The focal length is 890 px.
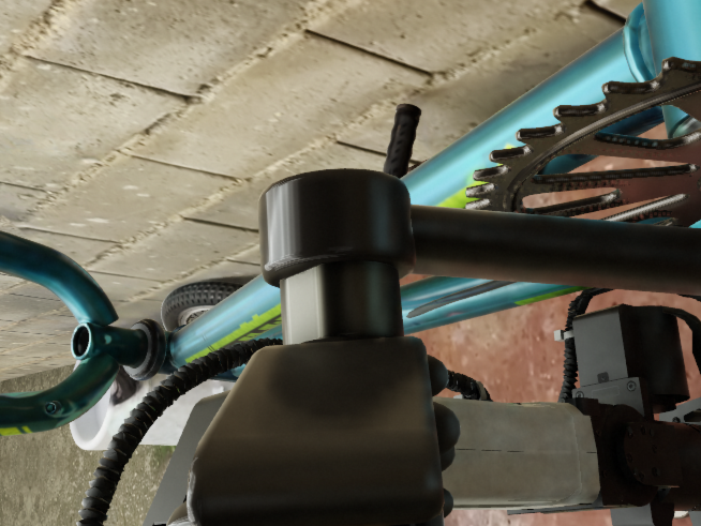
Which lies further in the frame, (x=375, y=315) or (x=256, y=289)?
(x=256, y=289)

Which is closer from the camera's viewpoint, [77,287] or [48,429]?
[48,429]

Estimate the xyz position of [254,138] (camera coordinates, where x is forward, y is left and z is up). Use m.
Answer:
(1.198, 0.130, 0.169)

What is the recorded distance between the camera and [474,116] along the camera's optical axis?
3.773 feet

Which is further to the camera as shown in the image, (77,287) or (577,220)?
(77,287)

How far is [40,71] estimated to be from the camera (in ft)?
3.24

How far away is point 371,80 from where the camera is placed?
3.429ft

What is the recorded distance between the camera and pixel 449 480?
1.368 feet

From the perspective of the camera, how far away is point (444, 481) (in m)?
0.41

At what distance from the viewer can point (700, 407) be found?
642mm

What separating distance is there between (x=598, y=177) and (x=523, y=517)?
699 mm

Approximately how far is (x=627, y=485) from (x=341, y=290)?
0.41 meters

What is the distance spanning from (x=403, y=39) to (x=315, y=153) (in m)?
0.33

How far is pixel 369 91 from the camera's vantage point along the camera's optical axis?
107.5cm

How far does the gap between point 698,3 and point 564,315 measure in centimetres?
65.3

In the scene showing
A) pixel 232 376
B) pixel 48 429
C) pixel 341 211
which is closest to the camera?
pixel 341 211

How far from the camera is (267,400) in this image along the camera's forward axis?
9.8cm

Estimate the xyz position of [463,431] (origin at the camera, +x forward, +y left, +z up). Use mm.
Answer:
(432, -55, -82)

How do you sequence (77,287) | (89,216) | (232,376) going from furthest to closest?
(89,216) → (232,376) → (77,287)

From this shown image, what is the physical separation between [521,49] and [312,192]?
91.3 centimetres

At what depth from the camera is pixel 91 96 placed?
105.5 centimetres

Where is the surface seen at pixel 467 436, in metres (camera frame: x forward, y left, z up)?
(0.432, -0.057, -0.084)

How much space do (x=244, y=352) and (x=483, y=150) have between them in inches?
5.10
